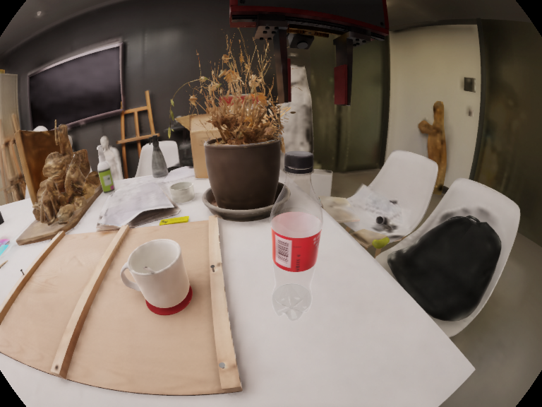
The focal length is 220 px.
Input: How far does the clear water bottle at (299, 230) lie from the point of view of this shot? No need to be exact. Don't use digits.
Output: Nine inches.
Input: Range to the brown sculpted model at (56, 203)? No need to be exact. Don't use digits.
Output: Twenty inches.
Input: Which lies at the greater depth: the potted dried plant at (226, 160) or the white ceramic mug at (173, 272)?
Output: The potted dried plant.
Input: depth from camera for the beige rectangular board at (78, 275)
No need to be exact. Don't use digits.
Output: Thirteen inches.
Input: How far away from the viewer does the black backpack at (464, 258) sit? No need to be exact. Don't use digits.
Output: Eighteen inches.
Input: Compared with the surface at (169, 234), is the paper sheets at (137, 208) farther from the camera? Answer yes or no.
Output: Yes.
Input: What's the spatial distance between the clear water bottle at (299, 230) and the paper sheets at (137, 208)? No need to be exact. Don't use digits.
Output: Twenty-four inches.
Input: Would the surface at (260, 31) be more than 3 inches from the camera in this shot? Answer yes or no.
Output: Yes.
